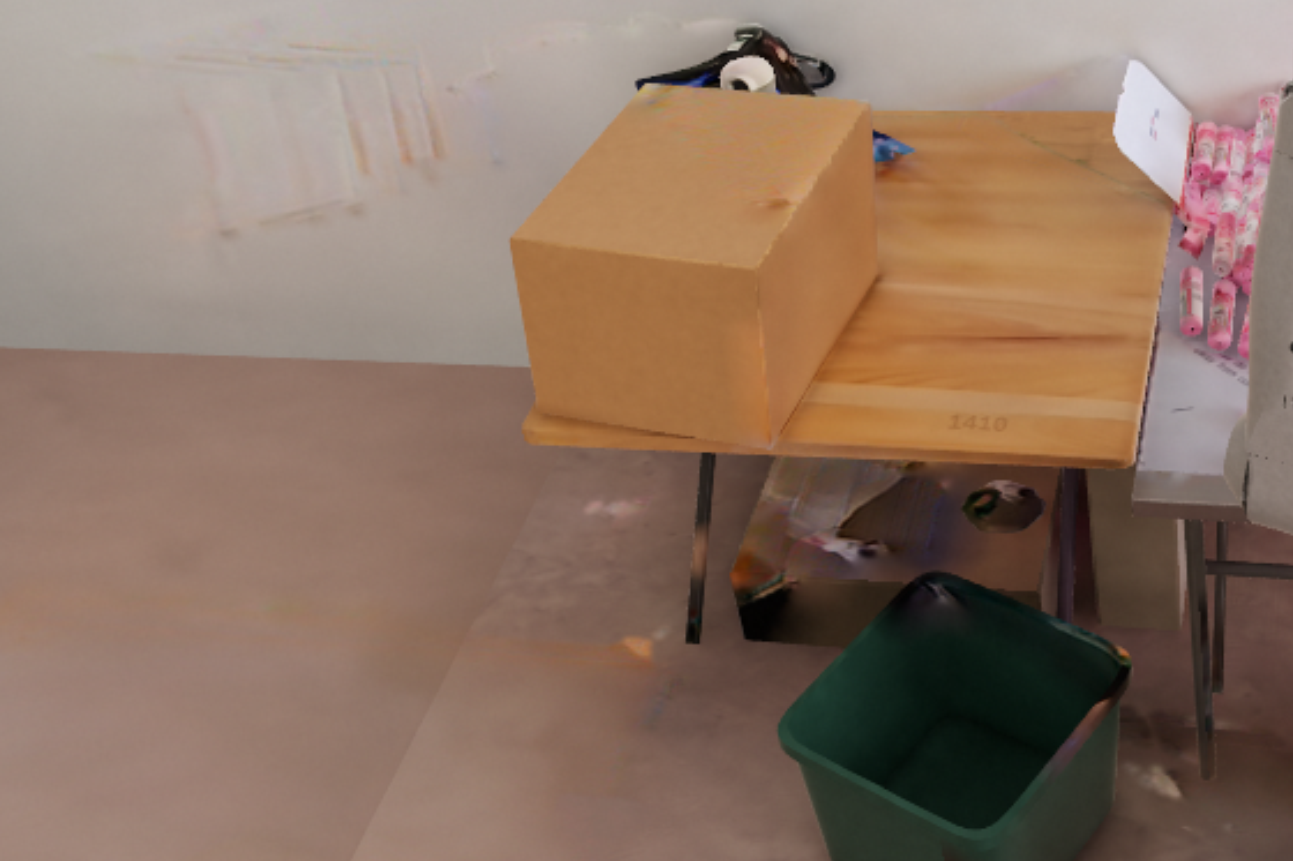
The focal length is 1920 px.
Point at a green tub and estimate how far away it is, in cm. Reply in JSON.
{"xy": [1005, 795], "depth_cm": 243.7}
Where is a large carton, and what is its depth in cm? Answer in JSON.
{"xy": [716, 342], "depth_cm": 219.6}
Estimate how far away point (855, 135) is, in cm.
235.0
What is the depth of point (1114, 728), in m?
2.314
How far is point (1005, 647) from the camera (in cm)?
243.9
